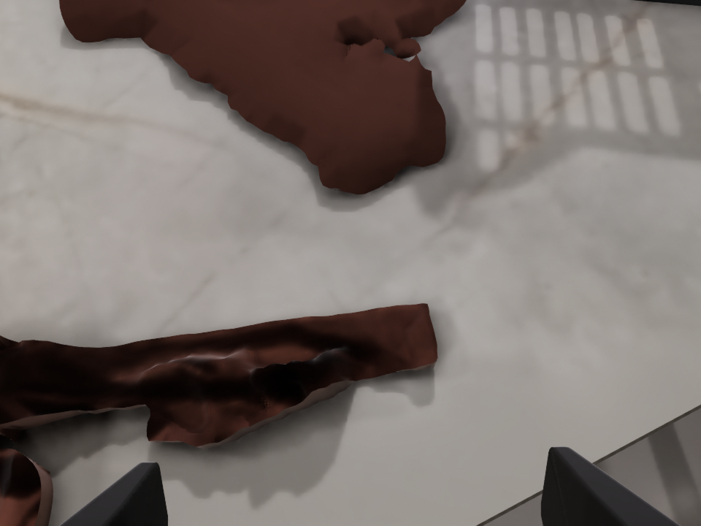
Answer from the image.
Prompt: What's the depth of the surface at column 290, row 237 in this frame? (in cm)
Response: 35.5 centimetres

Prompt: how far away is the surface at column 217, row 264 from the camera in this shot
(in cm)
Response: 34.8 centimetres

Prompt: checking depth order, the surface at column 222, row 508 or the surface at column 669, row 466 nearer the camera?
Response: The surface at column 222, row 508

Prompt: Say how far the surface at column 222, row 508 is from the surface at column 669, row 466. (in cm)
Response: 110.5 centimetres

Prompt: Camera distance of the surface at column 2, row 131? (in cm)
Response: 39.1 centimetres

